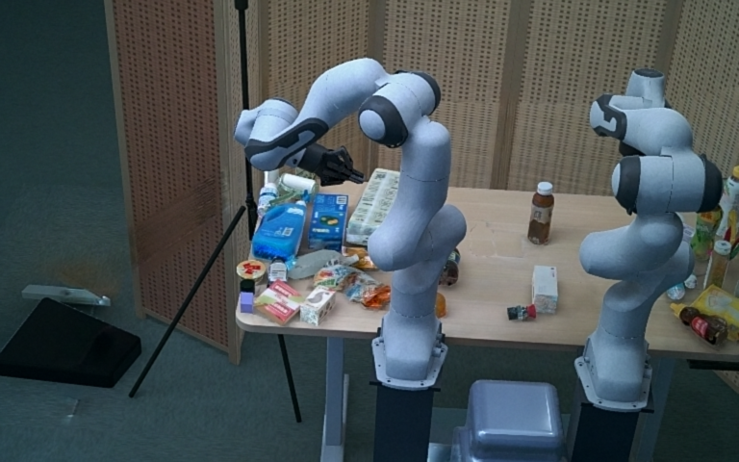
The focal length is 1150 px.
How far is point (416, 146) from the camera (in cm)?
244.8
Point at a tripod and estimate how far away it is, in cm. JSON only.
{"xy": [173, 323], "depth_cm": 360.7}
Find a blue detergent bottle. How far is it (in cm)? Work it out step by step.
Position in the image: (276, 228)
Edge pixels: (261, 219), (303, 228)
Size in the image = √((303 − 261)² + (228 − 219)²) = 43 px
Real size ≈ 11.8 cm
Distance = focal length × real size ÷ size in the image = 1150 × 11.8 ÷ 43 = 315.6 cm
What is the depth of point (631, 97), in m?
2.655
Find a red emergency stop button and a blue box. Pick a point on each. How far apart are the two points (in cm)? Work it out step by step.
Red emergency stop button: pixel (517, 315), depth ≈ 293.0 cm
Blue box: pixel (332, 223), depth ≈ 317.7 cm
Gap across the image ≈ 53.5 cm
Depth gap = 317.7 − 293.0 = 24.7 cm
Total distance = √(gap across the image² + depth gap²) = √(53.5² + 24.7²) = 58.9 cm
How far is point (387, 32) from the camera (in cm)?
408.7
